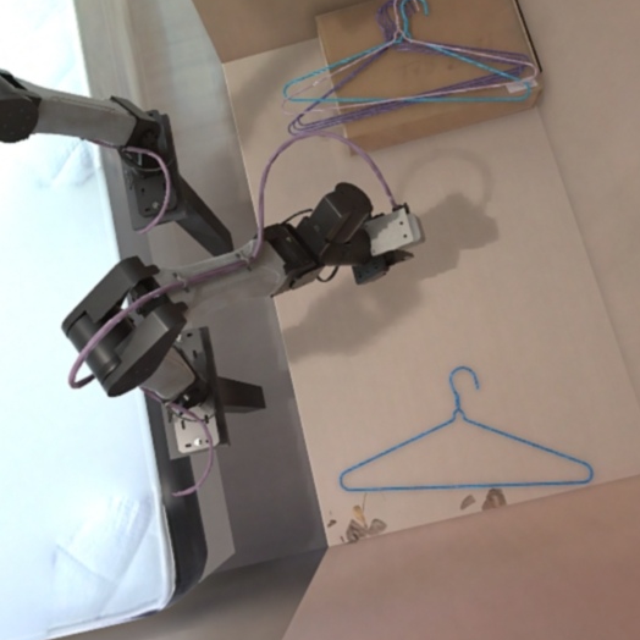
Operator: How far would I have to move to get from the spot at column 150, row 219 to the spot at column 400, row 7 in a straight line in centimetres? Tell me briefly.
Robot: Around 59.1cm, point to point.
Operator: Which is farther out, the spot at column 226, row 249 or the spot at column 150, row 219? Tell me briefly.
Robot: My answer is the spot at column 226, row 249.
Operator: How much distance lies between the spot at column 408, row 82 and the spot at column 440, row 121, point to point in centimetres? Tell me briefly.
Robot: About 8.9cm, straight-line.
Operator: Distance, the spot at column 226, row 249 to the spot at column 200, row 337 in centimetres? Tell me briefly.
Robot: roughly 58.0cm
